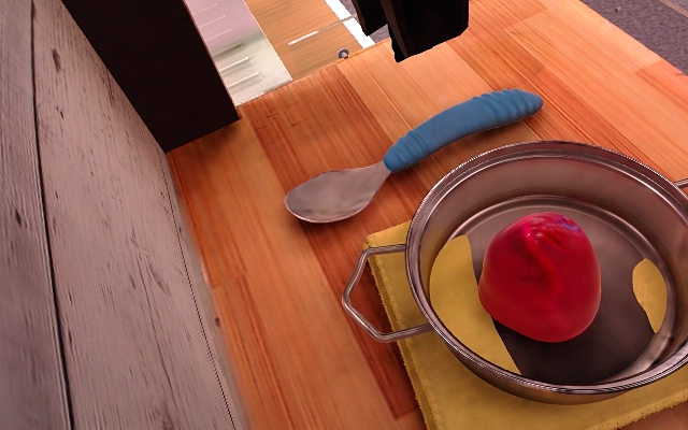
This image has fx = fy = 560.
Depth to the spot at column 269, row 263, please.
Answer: 10.0 inches
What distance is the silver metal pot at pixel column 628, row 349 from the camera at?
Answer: 7.5 inches
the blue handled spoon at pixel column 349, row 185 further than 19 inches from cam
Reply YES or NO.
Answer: NO
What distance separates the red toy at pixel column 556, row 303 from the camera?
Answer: 7.2 inches
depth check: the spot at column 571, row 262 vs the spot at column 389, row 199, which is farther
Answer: the spot at column 389, row 199
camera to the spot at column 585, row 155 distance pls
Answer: 8.4 inches
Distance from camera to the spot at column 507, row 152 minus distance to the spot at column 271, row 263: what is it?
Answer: -1.3 inches
